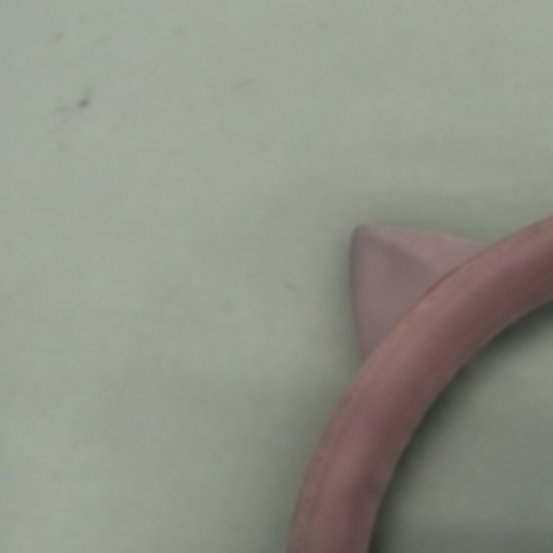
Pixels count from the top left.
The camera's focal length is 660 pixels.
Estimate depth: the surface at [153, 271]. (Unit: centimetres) Its depth is about 18.7 centimetres.
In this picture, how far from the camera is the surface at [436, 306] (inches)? Maybe 5.5 inches.
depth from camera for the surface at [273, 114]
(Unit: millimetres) Depth: 212 millimetres.
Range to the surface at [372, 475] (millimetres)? About 130 millimetres from the camera.
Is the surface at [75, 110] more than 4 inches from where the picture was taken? Yes.
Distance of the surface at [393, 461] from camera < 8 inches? Yes.
